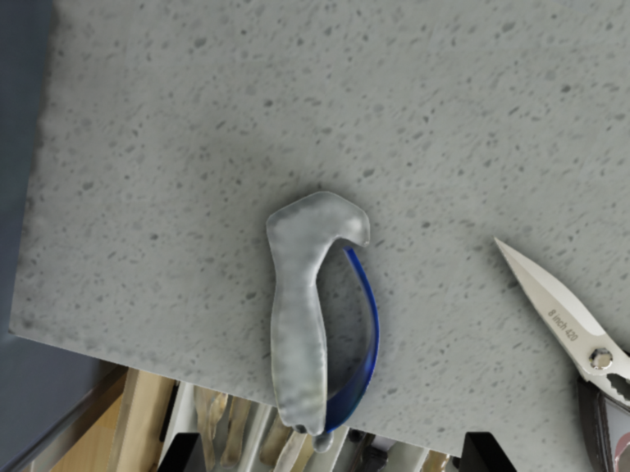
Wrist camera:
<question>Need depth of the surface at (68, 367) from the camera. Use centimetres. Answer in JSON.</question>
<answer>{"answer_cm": 21.1}</answer>
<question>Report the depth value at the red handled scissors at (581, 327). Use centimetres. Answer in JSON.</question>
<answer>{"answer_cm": 14.2}</answer>
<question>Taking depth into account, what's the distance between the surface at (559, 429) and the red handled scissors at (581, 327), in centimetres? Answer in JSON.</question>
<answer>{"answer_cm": 7.7}</answer>
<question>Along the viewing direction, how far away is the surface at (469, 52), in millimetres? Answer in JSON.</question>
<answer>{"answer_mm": 127}</answer>
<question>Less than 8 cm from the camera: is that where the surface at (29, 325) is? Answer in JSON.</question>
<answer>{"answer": false}</answer>
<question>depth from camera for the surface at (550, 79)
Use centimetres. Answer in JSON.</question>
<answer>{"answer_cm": 13.0}</answer>
